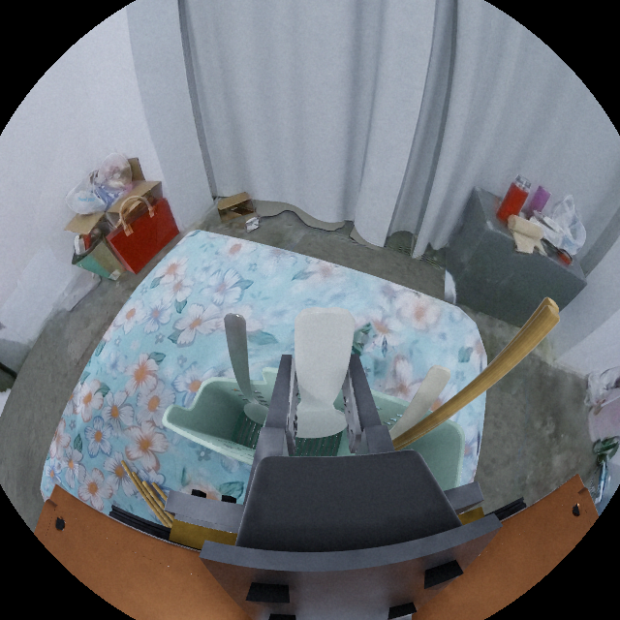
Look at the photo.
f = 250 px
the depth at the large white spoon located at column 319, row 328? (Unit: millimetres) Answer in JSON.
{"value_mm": 80}
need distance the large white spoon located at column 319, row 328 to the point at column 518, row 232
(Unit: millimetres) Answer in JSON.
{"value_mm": 978}
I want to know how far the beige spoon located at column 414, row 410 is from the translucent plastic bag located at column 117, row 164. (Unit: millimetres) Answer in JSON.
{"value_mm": 1522}
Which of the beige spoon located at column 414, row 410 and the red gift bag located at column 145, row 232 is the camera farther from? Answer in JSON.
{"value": "red gift bag"}
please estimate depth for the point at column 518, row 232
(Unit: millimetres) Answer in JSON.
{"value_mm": 631}
